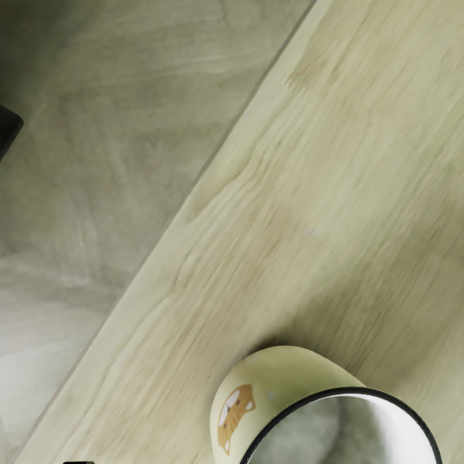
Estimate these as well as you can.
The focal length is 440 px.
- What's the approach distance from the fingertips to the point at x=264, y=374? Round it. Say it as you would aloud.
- Eight centimetres
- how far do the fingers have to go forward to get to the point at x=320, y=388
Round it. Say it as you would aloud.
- Six centimetres
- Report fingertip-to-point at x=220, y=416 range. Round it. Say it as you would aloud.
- Twelve centimetres
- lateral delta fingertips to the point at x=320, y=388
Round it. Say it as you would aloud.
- Three centimetres to the right
